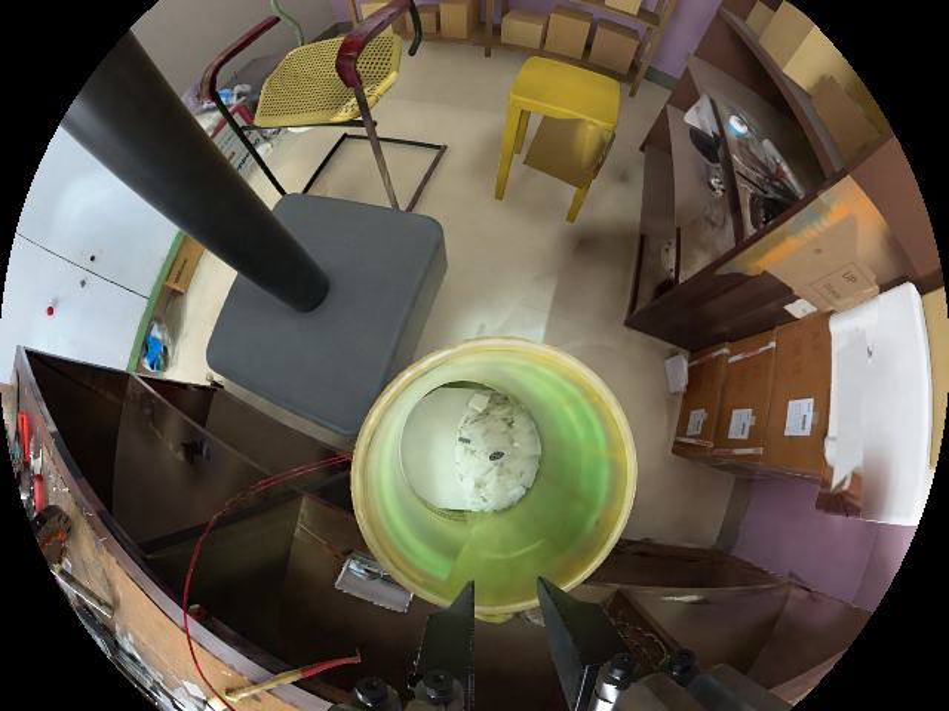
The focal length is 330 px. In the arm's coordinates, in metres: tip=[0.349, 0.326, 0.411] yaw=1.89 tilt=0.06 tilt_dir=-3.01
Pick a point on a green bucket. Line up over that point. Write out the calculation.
Green bucket: at (598, 498)
Where the gripper would land: (478, 459)
Offset right in the picture ≈ 0.130 m
Offset up in the picture ≈ -0.028 m
Picture right, in the arm's axes = (cos(yaw), sin(yaw)) = (cos(1.89), sin(1.89)) = (-0.314, 0.949)
Picture up, in the arm's axes = (-sin(yaw), cos(yaw)) = (-0.949, -0.314)
Move = offset right · picture right + offset up · picture up = 0.130 · (-0.314, 0.949) + (-0.028) · (-0.949, -0.314) = (-0.014, 0.132) m
New position = tip + move = (0.349, 0.326) + (-0.014, 0.132) = (0.335, 0.458) m
Distance to move = √((-0.014)² + 0.132²) = 0.133 m
Lined up to begin with (within 0.02 m)? 0.133 ≥ 0.02, so no
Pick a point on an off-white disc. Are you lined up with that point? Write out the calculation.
Off-white disc: at (430, 467)
Where the gripper would land: (478, 459)
Offset right in the picture ≈ -0.082 m
Offset up in the picture ≈ -0.016 m
Picture right, in the arm's axes = (cos(yaw), sin(yaw)) = (cos(1.89), sin(1.89)) = (-0.314, 0.949)
Picture up, in the arm's axes = (-sin(yaw), cos(yaw)) = (-0.949, -0.314)
Move = offset right · picture right + offset up · picture up = -0.082 · (-0.314, 0.949) + (-0.016) · (-0.949, -0.314) = (0.041, -0.073) m
New position = tip + move = (0.349, 0.326) + (0.041, -0.073) = (0.390, 0.253) m
Distance to move = √(0.041² + (-0.073)²) = 0.084 m
Lined up (within 0.02 m)? 0.084 ≥ 0.02, so no
